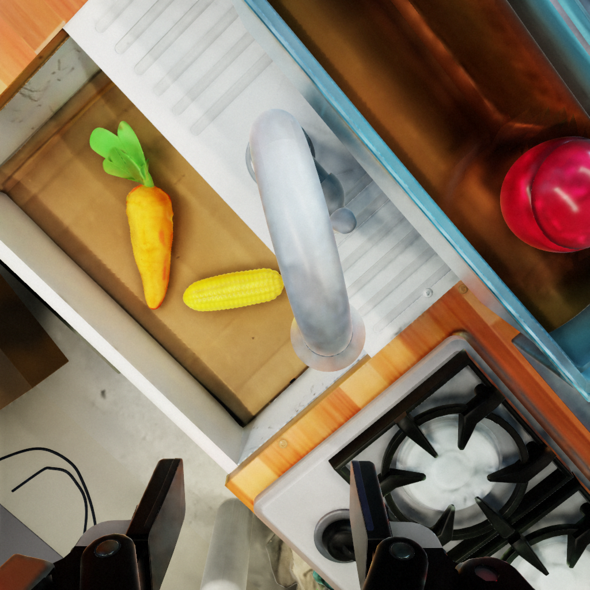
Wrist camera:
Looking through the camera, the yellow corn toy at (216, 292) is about 42.8 centimeters away.
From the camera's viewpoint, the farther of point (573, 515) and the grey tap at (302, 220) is point (573, 515).
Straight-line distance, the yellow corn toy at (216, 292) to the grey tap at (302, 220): 29.4 centimeters.
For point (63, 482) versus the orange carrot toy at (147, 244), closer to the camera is the orange carrot toy at (147, 244).
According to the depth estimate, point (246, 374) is 47.2 centimeters from the camera.
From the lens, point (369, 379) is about 38.5 centimeters away.
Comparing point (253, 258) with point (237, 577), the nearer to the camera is point (253, 258).
